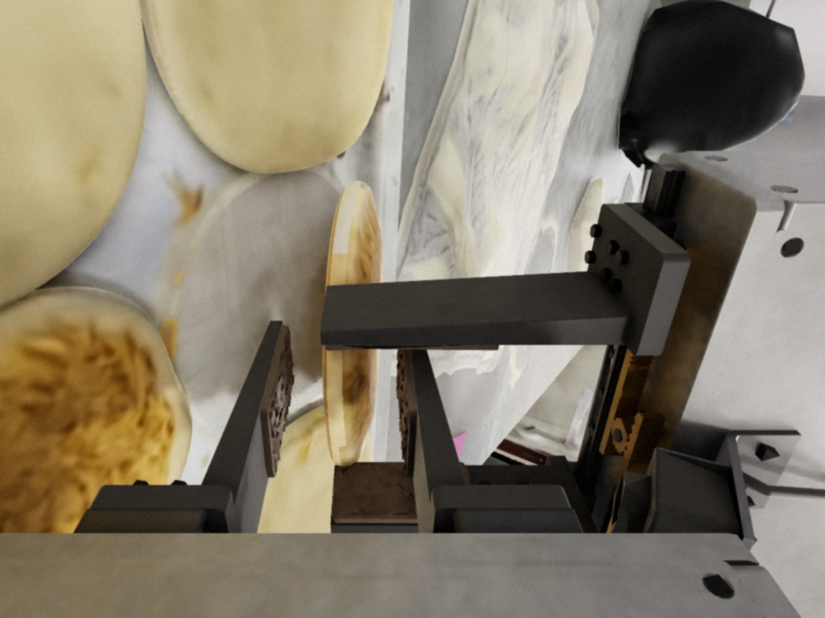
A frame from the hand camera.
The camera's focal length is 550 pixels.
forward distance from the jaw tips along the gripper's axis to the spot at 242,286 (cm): 1.7
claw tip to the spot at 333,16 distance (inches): 4.4
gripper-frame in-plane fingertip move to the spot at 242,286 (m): left by 0.037 and up by 0.018
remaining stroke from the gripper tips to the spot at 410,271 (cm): 12.2
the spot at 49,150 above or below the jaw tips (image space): above
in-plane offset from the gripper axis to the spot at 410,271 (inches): right by 1.3 and down by 1.0
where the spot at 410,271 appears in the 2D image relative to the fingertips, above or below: above
